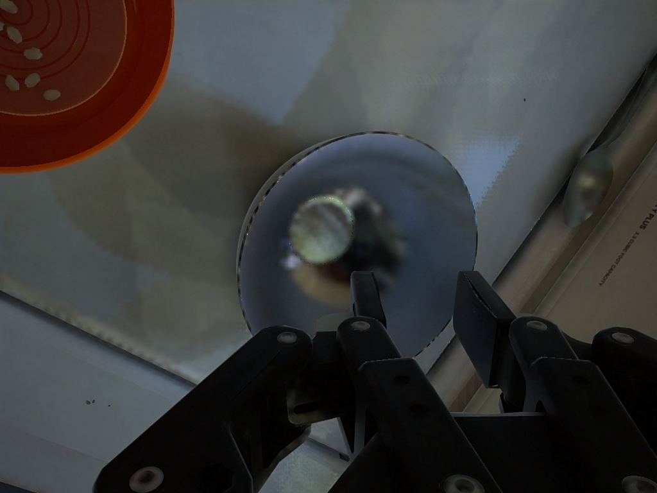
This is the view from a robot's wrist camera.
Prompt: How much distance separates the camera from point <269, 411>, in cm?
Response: 12.2 cm

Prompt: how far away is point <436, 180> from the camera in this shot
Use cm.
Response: 25.1 cm

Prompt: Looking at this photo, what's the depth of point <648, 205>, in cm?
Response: 33.0 cm

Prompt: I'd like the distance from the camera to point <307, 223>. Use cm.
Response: 27.6 cm

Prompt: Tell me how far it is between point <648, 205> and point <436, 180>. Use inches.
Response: 6.9 in

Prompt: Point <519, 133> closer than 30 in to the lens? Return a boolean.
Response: true

